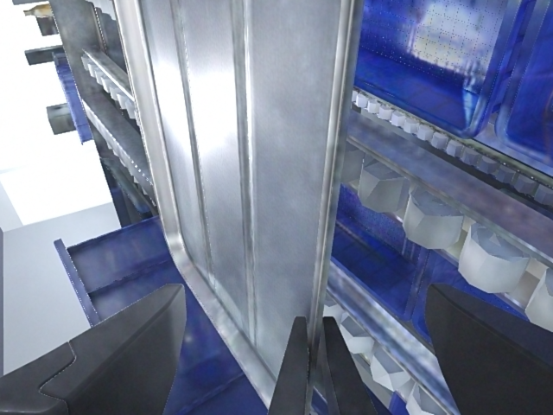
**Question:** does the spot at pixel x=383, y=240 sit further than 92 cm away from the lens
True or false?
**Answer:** True.

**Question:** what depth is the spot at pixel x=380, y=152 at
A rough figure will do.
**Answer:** Around 26 cm.

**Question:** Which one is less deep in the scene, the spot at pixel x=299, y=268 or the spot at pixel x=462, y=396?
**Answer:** The spot at pixel x=462, y=396.

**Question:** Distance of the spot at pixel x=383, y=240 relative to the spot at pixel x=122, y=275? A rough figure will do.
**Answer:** Around 73 cm.

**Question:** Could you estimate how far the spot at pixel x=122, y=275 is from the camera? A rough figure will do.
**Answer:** Around 66 cm.

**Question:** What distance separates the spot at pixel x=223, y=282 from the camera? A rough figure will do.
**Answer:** Around 24 cm.

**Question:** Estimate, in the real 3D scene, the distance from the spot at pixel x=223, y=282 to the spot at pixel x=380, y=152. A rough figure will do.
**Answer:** Around 12 cm.

